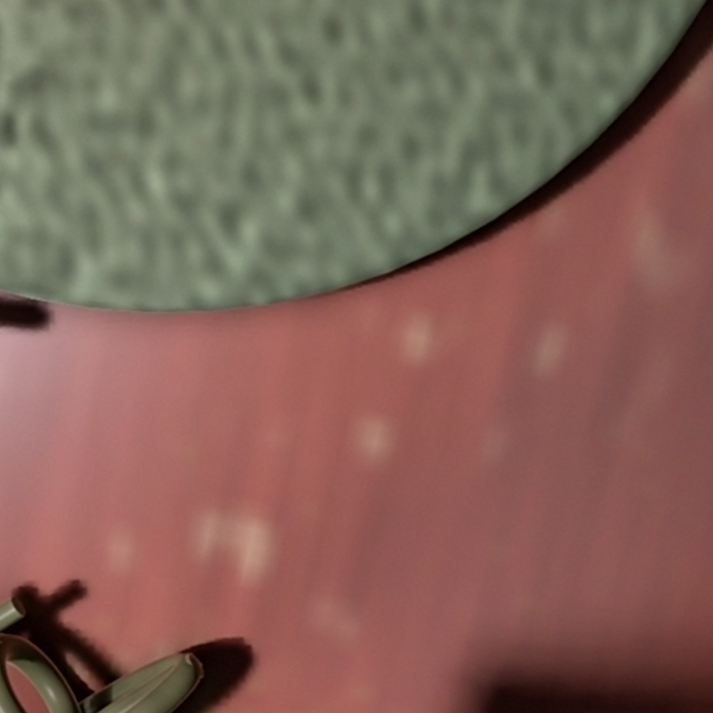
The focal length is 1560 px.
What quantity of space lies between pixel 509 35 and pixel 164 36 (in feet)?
0.10

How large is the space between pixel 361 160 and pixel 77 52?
1.04 inches

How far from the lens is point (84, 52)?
0.14 metres

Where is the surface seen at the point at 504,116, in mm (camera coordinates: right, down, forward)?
(13, -21, 140)

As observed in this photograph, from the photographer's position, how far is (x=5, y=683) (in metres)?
0.15

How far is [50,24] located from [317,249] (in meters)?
0.03

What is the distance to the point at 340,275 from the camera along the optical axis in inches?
5.62

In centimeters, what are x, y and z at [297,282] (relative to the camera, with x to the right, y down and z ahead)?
(-0.5, -0.7, 14.3)

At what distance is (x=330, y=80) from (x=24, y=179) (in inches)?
1.13

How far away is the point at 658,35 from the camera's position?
0.14m

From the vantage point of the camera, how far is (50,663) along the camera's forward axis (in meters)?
0.16

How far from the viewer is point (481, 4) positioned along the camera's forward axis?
0.453 ft

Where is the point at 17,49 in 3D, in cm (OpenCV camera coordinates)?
(-2.9, -2.7, 14.0)

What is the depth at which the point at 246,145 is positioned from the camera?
5.54 inches

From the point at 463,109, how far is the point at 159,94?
27 mm

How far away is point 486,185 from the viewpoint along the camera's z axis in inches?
5.54

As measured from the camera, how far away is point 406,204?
0.14 meters
